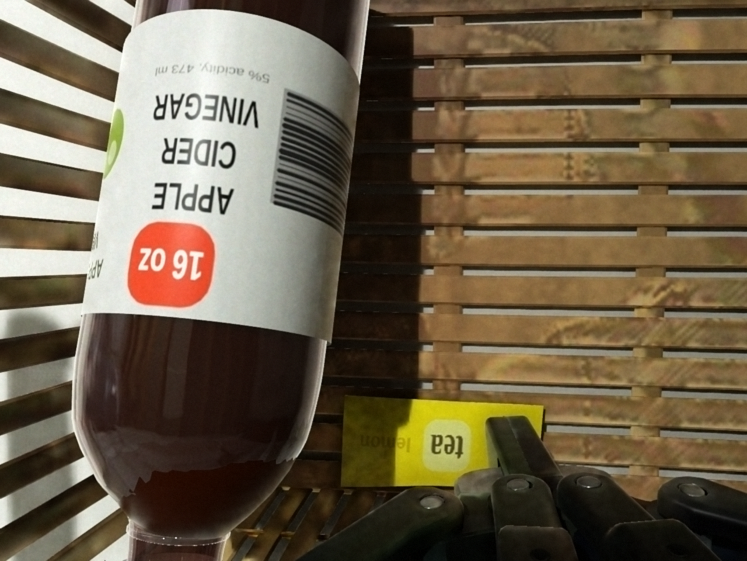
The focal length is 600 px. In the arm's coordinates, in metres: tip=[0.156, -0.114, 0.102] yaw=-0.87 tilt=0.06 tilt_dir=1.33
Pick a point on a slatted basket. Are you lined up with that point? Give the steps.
Slatted basket: pixel (696, 34)
Spot straight below the gripper: (499, 429)
Gap right in the picture: about 0.062 m
Gap up in the picture: about 0.119 m
Picture right, in the arm's axes = (cos(yaw), sin(yaw)) = (cos(-0.87), sin(-0.87)) = (0.645, -0.764)
Picture up, in the arm's axes = (-sin(yaw), cos(yaw)) = (0.764, 0.645)
Move = gap right * picture right + gap up * picture up = 0.062 * (0.645, -0.764) + 0.119 * (0.764, 0.645) = (0.131, 0.029) m
New position = tip + move = (0.156, -0.114) + (0.131, 0.029) = (0.287, -0.085) m
Length of the move = sqrt(0.131^2 + 0.029^2) = 0.134 m
Lined up (within 0.02 m)? 0.134 >= 0.02, so no
